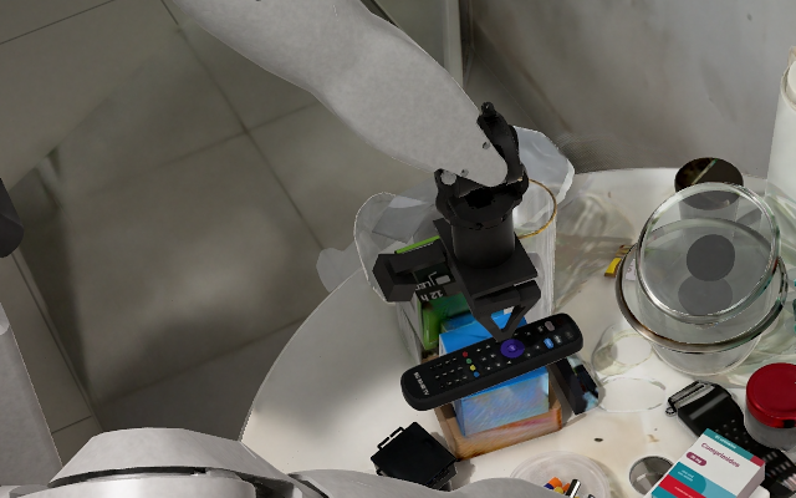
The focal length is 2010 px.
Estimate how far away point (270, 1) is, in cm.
162.7
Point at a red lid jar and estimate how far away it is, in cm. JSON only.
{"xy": [781, 436], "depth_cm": 200.2}
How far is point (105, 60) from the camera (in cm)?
364.0
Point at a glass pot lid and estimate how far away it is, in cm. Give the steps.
Pixel: (713, 242)
Endpoints: (654, 306), (761, 199)
Size in the image = √((761 - 654)² + (306 - 199)²) = 151 px
Physical size ≈ 15.3 cm
Depth = focal length × physical size / size in the image = 2010 × 15.3 / 151 = 203.7 cm
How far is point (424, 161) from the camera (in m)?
1.72
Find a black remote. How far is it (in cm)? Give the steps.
Pixel: (489, 356)
Endpoints: (403, 395), (579, 329)
Size in the image = √((579 - 403)² + (395 - 329)²) = 188 px
Physical size ≈ 18.9 cm
Depth = focal length × physical size / size in the image = 2010 × 18.9 / 188 = 202.1 cm
